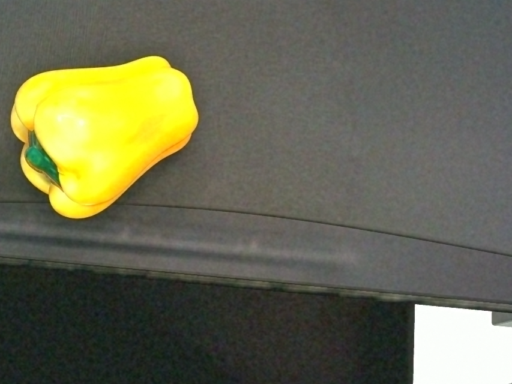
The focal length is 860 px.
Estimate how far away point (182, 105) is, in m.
0.285
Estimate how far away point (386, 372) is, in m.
1.054
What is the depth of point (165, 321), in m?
1.053
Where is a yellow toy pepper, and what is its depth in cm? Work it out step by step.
Pixel: (100, 123)
Opposite edges: (27, 146), (198, 113)
Span in the image = √((198 - 27)² + (146 - 113)²) = 174 px
Real span ≈ 5.7 cm
Distance from the camera = focal length · real span / span in the image = 860 · 5.7 / 174 = 28.2 cm
